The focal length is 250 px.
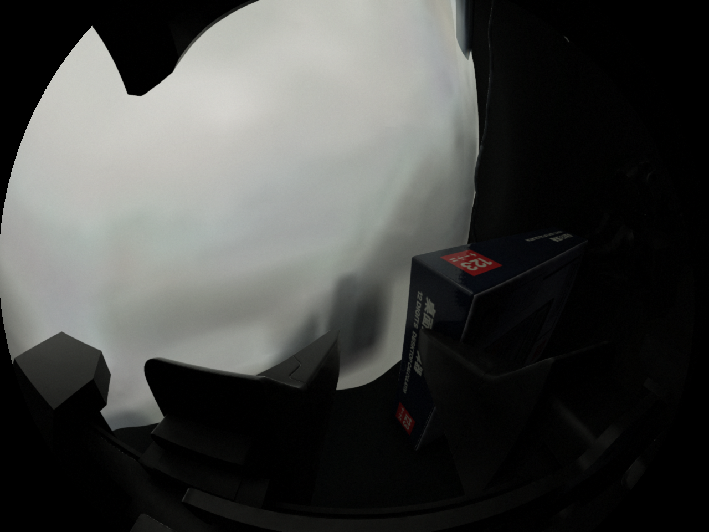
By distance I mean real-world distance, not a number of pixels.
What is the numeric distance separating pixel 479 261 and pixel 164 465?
12.9 cm

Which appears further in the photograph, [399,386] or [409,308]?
[399,386]

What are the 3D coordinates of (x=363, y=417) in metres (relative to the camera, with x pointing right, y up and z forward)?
(0.007, -0.120, 0.168)

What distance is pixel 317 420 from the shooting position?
2.44 inches

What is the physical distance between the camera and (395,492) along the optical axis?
11.0 centimetres

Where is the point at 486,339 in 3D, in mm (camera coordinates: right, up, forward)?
(64, -36, 104)

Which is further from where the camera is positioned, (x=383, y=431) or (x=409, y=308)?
(x=383, y=431)

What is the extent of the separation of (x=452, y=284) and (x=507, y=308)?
0.133 feet

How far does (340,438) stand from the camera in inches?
5.94

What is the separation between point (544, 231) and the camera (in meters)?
0.156

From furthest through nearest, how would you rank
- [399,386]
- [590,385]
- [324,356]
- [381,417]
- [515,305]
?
[381,417], [399,386], [515,305], [324,356], [590,385]

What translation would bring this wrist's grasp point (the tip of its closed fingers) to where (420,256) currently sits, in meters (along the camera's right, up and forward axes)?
(0.018, 0.038, 0.002)

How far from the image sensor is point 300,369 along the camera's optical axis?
6.2 cm

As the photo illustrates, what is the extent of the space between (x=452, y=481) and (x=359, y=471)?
6.5 cm

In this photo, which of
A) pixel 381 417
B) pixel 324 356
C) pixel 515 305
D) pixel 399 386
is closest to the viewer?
pixel 324 356

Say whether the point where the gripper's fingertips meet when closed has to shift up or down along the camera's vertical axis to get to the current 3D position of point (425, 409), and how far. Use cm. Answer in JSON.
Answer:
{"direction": "down", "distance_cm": 4.8}

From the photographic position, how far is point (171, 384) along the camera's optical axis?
33 millimetres

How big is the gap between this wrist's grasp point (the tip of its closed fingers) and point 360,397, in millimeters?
112

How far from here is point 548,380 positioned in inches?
1.29

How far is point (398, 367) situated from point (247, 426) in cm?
20.3

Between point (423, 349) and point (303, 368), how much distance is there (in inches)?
2.18

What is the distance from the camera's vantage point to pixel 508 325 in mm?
114

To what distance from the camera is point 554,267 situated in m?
0.115

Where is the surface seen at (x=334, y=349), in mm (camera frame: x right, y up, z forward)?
(-7, -30, 85)

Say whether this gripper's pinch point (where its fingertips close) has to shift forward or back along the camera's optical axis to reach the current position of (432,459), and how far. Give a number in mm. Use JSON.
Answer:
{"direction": "forward", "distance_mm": 24}

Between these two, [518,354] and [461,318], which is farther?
[518,354]

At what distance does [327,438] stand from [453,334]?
13.1cm
